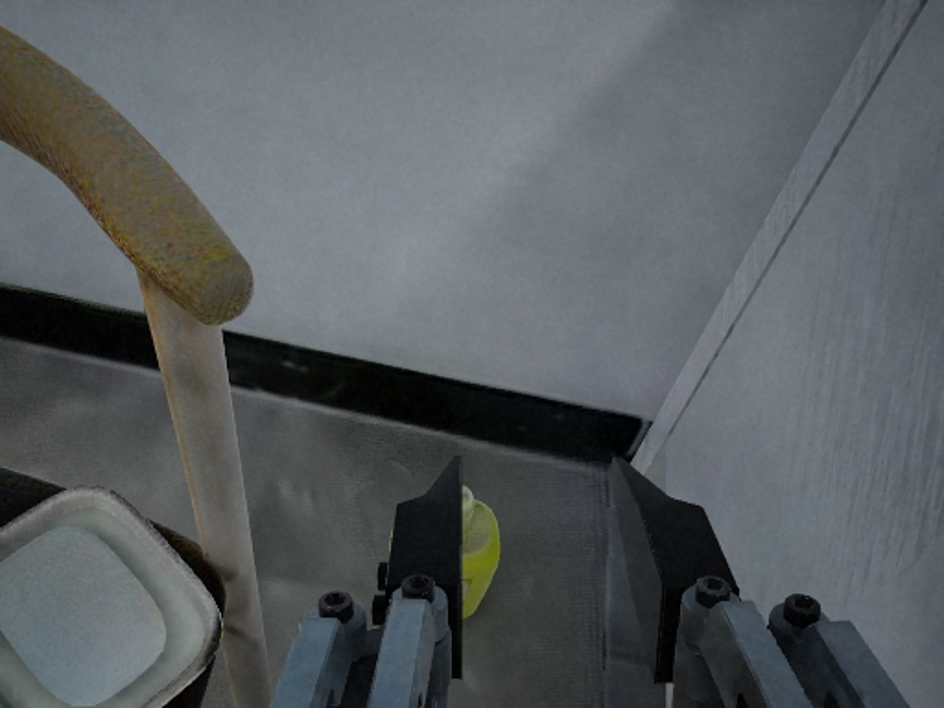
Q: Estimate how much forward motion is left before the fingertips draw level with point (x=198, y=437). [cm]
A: About 16.9 cm
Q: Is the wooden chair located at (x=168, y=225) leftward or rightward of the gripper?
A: Left
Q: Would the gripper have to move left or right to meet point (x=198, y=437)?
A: Left
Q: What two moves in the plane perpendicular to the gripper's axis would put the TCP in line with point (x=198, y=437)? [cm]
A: 13.3 cm left / 7.8 cm down
